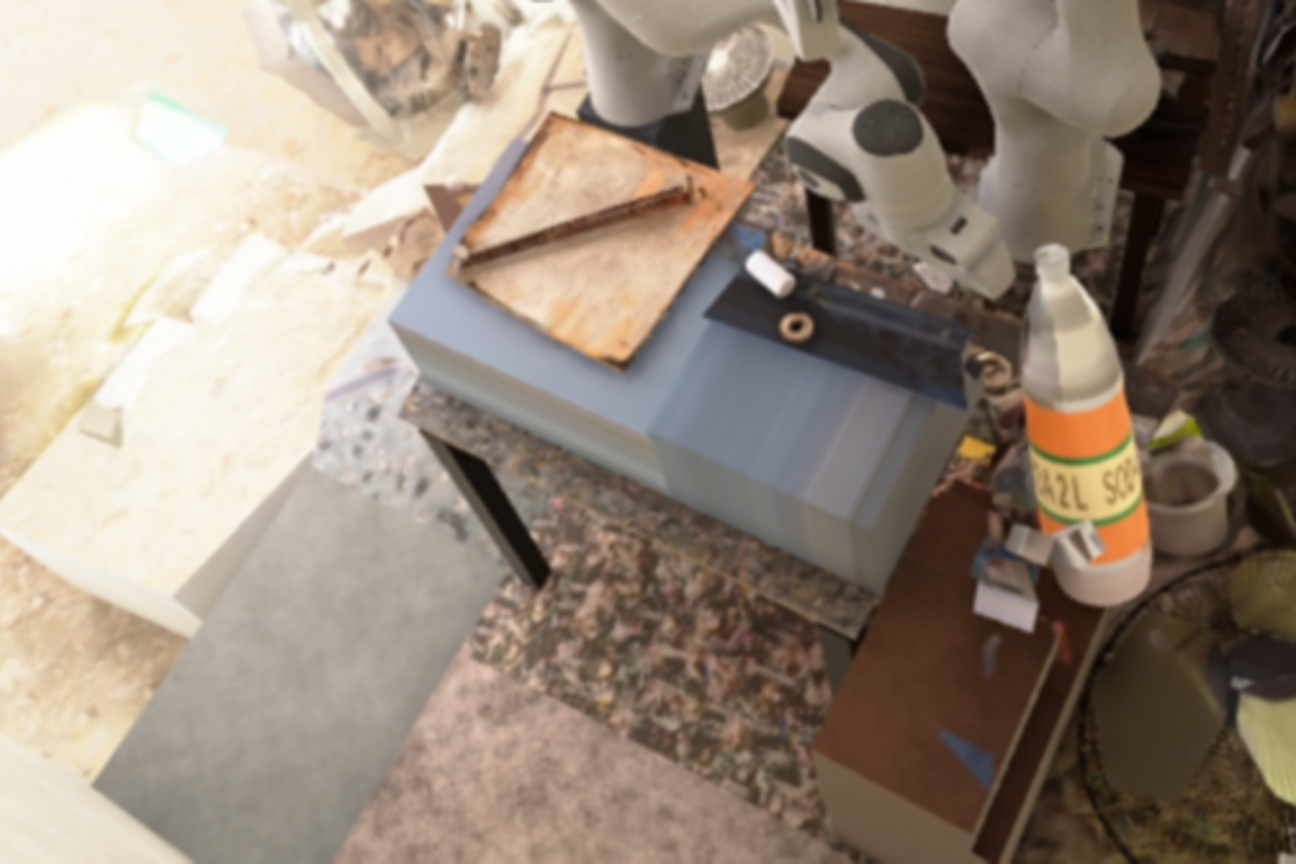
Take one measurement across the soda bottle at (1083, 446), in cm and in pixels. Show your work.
Physical size ≈ 10.6 cm
Opposite edges: (1031, 455), (1133, 438)
Size in pixels = sqrt((1133 - 1031)^2 + (455 - 438)^2) = 103 px
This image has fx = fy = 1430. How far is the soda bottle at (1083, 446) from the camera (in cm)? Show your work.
Distance from the camera = focal length * physical size / size in pixels = 1430 * 10.6 / 103 = 147.2 cm
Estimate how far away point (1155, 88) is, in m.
1.564
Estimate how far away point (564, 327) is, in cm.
171.1
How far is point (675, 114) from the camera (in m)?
2.169
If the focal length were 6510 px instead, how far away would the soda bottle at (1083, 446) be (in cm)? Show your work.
Distance from the camera = focal length * physical size / size in pixels = 6510 * 10.6 / 103 = 670.0 cm
